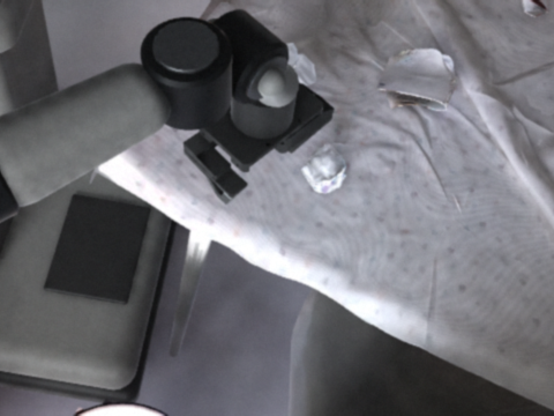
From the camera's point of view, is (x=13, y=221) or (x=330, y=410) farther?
(x=13, y=221)

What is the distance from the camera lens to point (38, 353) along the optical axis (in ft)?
4.261

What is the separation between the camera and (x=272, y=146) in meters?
0.678

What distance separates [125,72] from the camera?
0.522 m

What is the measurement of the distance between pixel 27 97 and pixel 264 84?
0.500m

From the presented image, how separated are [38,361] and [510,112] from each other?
2.831ft

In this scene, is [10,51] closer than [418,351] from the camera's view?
Yes

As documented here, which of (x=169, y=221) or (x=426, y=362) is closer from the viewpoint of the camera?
(x=426, y=362)

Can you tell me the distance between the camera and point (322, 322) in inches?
43.29

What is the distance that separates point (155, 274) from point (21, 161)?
3.104ft

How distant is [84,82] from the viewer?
0.519m

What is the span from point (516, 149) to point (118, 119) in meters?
0.590

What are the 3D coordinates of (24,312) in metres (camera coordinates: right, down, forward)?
(-0.438, 0.181, 1.327)

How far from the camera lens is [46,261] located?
1.378m

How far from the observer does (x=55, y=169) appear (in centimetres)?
50.0

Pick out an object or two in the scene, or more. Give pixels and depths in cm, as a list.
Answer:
- folded grey sheet [417,81]: 96.0 cm
- crumpled tissue [326,165]: 89.1 cm

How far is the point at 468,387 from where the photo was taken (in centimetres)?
107.9

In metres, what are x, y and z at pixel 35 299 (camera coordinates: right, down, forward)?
(-0.424, 0.161, 1.341)
